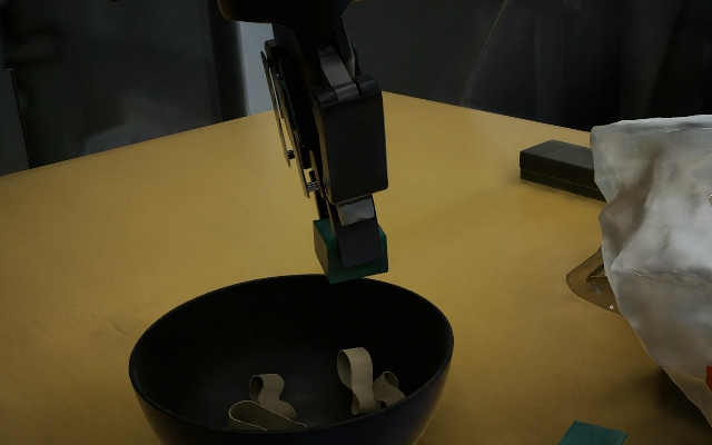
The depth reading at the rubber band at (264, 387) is 0.53m.
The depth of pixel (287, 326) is 0.56m.
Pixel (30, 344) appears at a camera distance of 0.65m.
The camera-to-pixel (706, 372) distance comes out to 0.45m.
